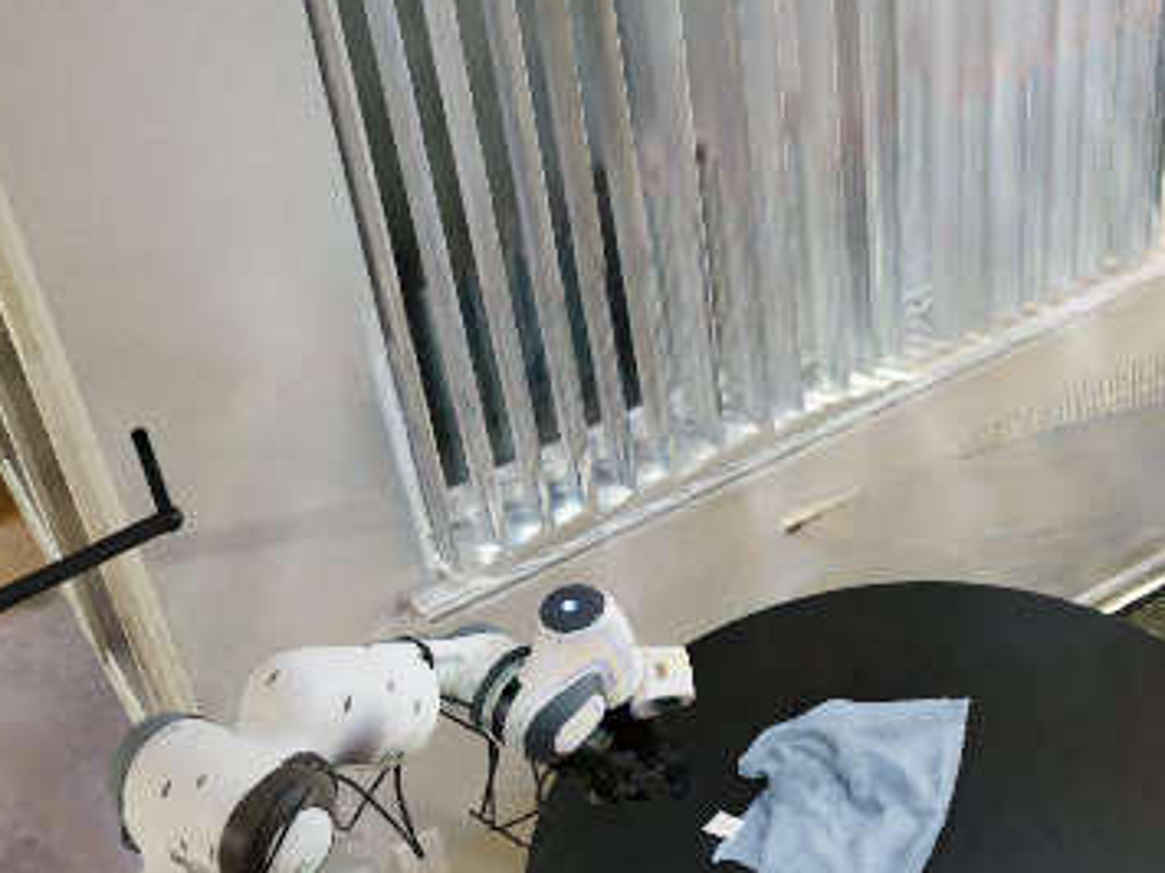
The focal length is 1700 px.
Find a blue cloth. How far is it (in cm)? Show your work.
Pixel: (874, 779)
Opposite edges: (738, 762), (944, 824)
Span in the image = √((944 − 738)² + (824 − 762)²) = 215 px
Actual span ≈ 30.1 cm
Distance = focal length × actual span ÷ span in the image = 1700 × 30.1 ÷ 215 = 238.0 cm
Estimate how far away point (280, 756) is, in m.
1.39
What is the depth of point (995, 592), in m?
2.64
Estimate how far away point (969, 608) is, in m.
2.61
